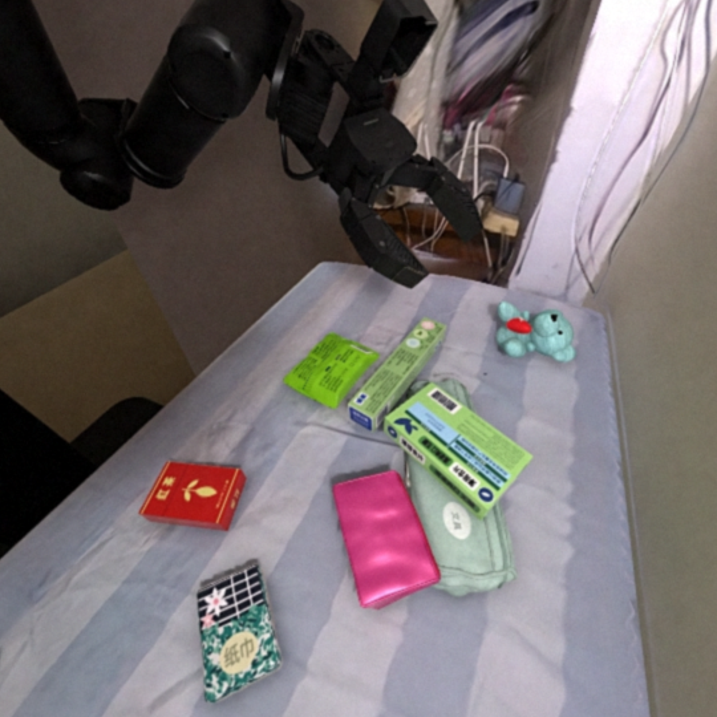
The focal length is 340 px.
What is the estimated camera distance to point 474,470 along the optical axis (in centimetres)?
30.6

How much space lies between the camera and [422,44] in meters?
0.28

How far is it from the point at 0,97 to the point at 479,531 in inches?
24.09

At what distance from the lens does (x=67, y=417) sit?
1308mm

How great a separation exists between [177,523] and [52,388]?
154.6 centimetres

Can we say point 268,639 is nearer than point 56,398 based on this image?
Yes

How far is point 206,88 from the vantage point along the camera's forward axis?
0.31m

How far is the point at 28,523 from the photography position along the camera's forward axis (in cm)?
53.1

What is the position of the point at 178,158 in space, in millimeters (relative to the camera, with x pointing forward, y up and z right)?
(410, 248, -220)

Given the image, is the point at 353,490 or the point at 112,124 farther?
the point at 112,124

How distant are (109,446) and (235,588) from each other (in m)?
0.76

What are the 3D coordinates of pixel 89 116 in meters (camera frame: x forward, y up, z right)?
(0.428, 0.315, -0.346)

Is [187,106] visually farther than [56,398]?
No

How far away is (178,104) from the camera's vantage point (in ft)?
1.13

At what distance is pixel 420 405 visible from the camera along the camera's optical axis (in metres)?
0.36

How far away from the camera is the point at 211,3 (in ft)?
0.95

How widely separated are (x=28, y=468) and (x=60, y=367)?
4.276ft
